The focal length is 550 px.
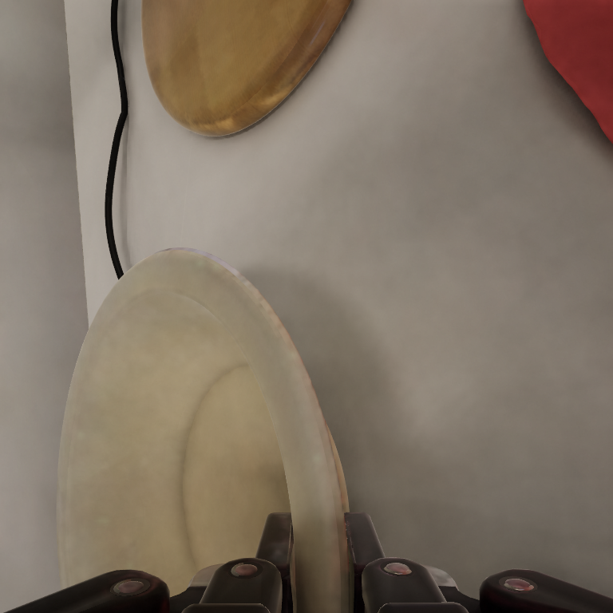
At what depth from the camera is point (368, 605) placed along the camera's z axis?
8.3cm

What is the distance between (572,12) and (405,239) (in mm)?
68

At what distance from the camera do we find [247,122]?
0.220m

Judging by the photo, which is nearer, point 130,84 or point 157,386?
point 157,386

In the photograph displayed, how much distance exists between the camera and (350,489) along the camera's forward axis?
175 millimetres

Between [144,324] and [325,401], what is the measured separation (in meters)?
0.067

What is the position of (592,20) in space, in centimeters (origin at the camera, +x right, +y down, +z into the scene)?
(6.1, -6.1, 11.8)

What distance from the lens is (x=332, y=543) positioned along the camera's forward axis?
0.103 metres

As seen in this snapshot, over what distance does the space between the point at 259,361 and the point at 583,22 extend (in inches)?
4.00

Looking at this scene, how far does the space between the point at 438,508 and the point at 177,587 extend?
0.362 feet

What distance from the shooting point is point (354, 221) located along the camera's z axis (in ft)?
0.589

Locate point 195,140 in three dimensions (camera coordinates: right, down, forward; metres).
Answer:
(-0.052, -0.078, 0.260)

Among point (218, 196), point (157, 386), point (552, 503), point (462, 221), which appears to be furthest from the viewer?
point (218, 196)

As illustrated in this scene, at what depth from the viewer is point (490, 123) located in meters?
0.144

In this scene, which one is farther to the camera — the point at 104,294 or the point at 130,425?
the point at 104,294

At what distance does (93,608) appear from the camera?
0.265 feet

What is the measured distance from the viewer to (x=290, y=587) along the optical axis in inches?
4.00

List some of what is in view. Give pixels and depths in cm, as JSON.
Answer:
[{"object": "thin black cable", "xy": [112, 248], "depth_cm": 29.8}]
